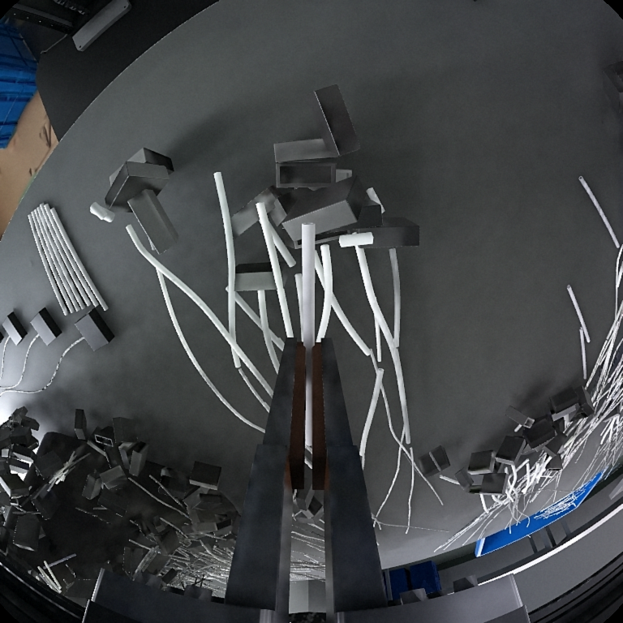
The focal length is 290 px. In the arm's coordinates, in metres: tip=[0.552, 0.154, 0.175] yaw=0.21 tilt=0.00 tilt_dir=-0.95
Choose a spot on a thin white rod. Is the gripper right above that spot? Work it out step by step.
Thin white rod: pixel (50, 250)
Where the gripper would land: (309, 270)
Offset right in the image ≈ -0.203 m
Offset up in the image ≈ 0.028 m
Image right, in the arm's axes = (cos(yaw), sin(yaw)) = (cos(0.21), sin(0.21)) = (0.978, 0.208)
Image up, in the arm's axes = (-sin(yaw), cos(yaw)) = (-0.208, 0.978)
Move = offset right · image right + offset up · image up = -0.203 · (0.978, 0.208) + 0.028 · (-0.208, 0.978) = (-0.204, -0.015) m
Goal = tip + move = (0.552, 0.154) + (-0.204, -0.015) = (0.348, 0.139) m
Distance to move = √((-0.204)² + (-0.015)²) = 0.205 m
Lined up (within 0.02 m)? 0.205 ≥ 0.02, so no
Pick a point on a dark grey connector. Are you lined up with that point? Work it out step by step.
Dark grey connector: pixel (102, 337)
Where the gripper would land: (309, 270)
Offset right in the image ≈ -0.164 m
Offset up in the image ≈ -0.046 m
Image right, in the arm's axes = (cos(yaw), sin(yaw)) = (cos(0.21), sin(0.21)) = (0.978, 0.208)
Image up, in the arm's axes = (-sin(yaw), cos(yaw)) = (-0.208, 0.978)
Move = offset right · image right + offset up · image up = -0.164 · (0.978, 0.208) + (-0.046) · (-0.208, 0.978) = (-0.151, -0.079) m
Goal = tip + move = (0.552, 0.154) + (-0.151, -0.079) = (0.401, 0.075) m
Distance to move = √((-0.151)² + (-0.079)²) = 0.170 m
Lined up (within 0.02 m)? 0.170 ≥ 0.02, so no
